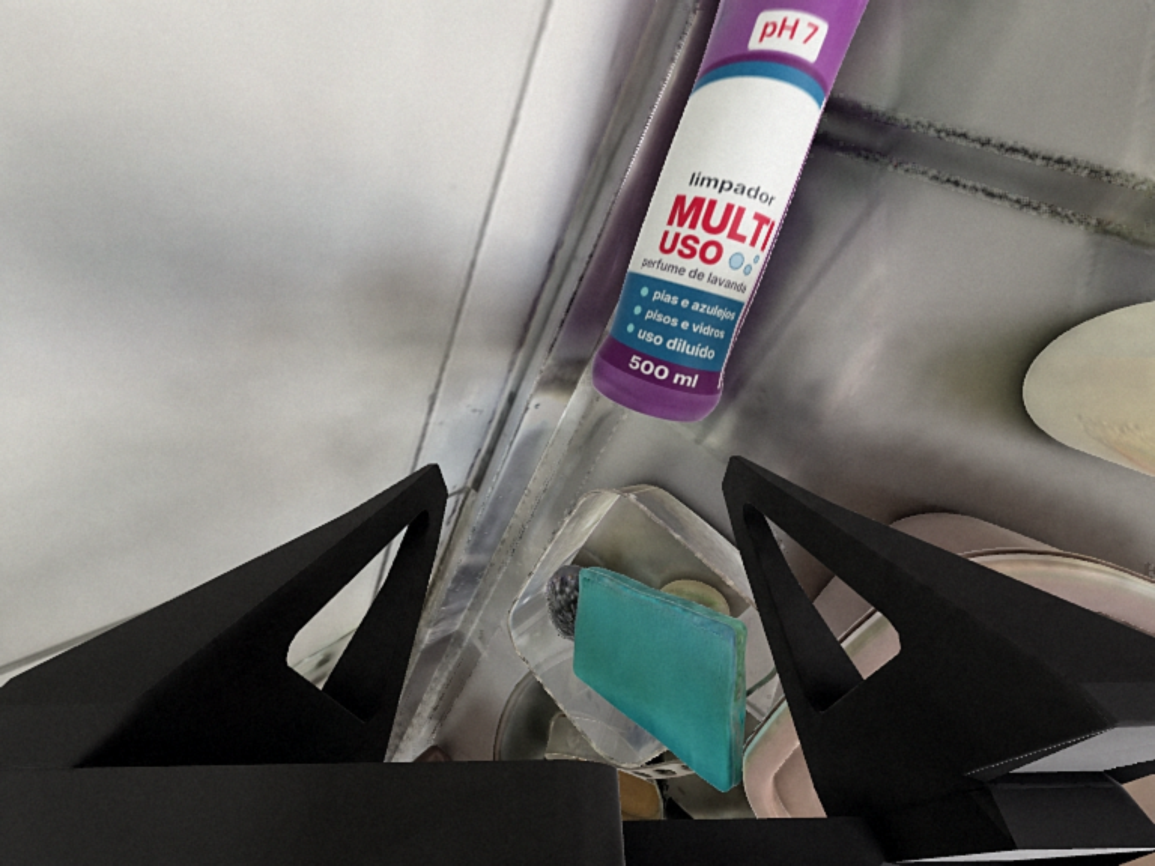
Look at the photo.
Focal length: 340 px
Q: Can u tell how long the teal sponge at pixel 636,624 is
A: I'd put the teal sponge at pixel 636,624 at 10.8 centimetres.
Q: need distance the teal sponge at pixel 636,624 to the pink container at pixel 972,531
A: That's roughly 15.4 centimetres.
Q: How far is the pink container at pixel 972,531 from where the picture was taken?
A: It's about 12.8 centimetres away.
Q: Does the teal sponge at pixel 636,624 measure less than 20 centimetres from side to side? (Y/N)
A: Y.
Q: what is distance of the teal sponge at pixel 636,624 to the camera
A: It's roughly 19.9 centimetres from the lens.
